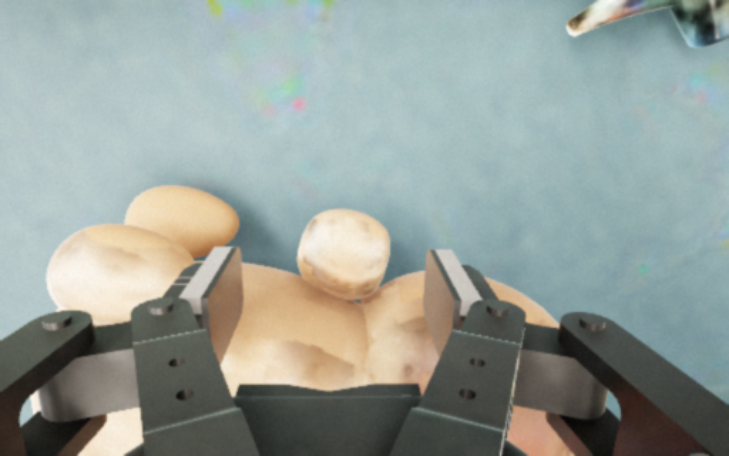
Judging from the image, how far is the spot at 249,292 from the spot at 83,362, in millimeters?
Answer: 71 mm.
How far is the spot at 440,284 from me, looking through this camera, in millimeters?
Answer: 133 mm.
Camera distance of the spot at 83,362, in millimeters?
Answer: 99 mm.
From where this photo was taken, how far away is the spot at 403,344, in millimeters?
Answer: 165 mm.
